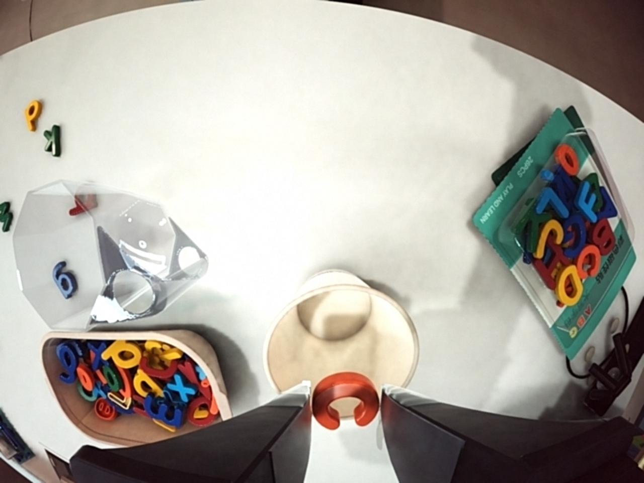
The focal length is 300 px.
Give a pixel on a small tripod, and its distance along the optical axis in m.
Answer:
[599, 374], 0.208 m

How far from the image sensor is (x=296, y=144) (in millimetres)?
206

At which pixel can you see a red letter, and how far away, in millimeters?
[153, 372], 189 millimeters

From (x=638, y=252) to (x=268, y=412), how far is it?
0.417 m

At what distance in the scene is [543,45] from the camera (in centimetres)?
88.0

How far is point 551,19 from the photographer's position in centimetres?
86.1

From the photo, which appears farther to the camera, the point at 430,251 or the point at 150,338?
the point at 430,251

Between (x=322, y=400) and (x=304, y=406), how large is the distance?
2.3 centimetres

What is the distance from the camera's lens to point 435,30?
0.196m

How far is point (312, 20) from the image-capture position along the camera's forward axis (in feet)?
0.638

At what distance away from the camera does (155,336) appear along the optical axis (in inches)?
6.61

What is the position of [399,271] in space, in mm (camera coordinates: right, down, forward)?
(57, 22, 217)

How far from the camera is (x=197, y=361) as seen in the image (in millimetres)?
170

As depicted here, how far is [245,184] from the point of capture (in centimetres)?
20.8

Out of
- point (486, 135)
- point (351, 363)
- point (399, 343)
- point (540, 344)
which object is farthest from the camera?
point (540, 344)

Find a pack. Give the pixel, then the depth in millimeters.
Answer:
(564, 221), 170 millimeters

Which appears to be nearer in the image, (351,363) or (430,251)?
(351,363)

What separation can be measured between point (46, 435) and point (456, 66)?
0.650 meters

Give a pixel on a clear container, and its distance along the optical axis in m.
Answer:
(119, 243), 0.127 m

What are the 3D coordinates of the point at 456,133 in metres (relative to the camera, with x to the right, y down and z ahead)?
(0.102, -0.082, 0.206)

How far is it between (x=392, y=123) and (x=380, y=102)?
18 mm
